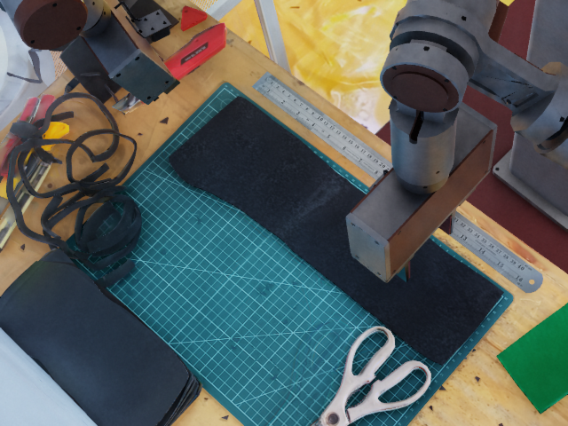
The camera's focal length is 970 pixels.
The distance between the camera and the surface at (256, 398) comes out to 1.068 m.
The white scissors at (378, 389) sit 1.041 m from the camera.
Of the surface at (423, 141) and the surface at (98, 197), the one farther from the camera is the surface at (98, 197).
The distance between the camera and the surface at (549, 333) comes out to 1.048 m.
